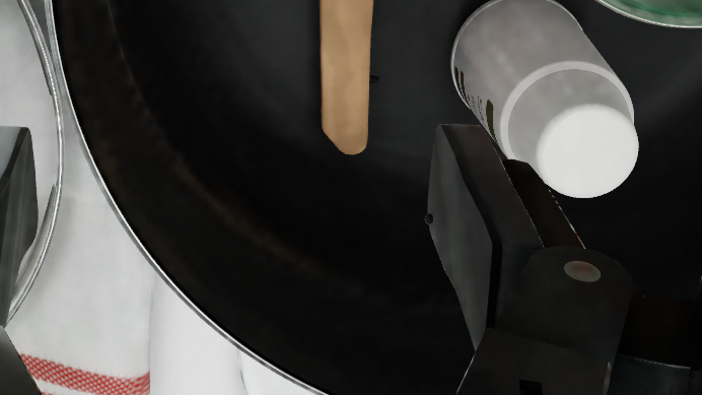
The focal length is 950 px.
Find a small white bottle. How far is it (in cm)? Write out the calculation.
Location: (559, 82)
Endpoints: (493, 140), (601, 55)
Span in pixels = √((601 − 493)² + (140 − 55)²) = 137 px
True span ≈ 3.7 cm
Distance from the camera = focal length × true span / span in pixels = 950 × 3.7 / 137 = 25.7 cm
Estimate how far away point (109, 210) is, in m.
0.32
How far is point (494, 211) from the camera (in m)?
0.13
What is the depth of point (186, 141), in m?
0.29
